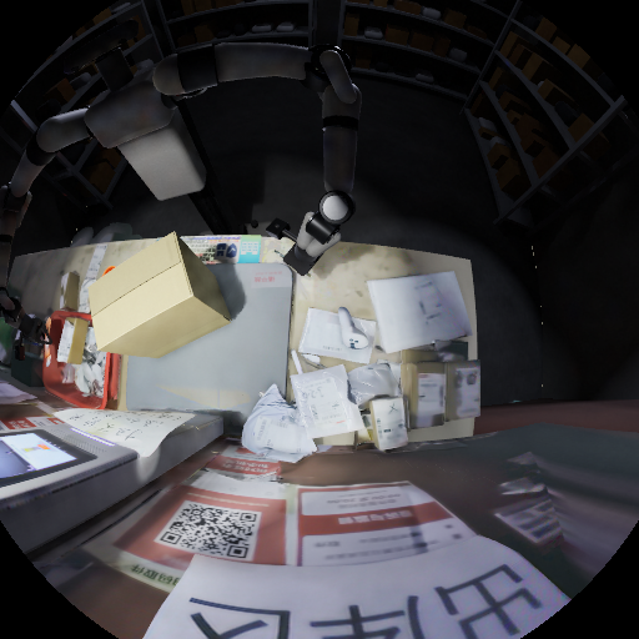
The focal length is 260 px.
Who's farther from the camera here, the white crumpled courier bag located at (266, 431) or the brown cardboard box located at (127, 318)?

The white crumpled courier bag is more distant.

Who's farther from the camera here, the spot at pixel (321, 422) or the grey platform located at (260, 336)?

The grey platform located at (260, 336) is more distant.

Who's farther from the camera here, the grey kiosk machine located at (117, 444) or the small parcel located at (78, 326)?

The small parcel is more distant.

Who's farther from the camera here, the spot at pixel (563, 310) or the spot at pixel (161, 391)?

The spot at pixel (563, 310) is more distant.

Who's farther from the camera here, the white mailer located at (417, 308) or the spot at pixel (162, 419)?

The white mailer located at (417, 308) is more distant.

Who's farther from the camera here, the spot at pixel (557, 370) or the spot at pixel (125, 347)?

The spot at pixel (557, 370) is more distant.

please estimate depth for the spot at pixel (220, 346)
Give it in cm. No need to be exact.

I'd say 66 centimetres.

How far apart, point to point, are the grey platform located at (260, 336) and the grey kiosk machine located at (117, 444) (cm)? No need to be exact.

approx 45 centimetres

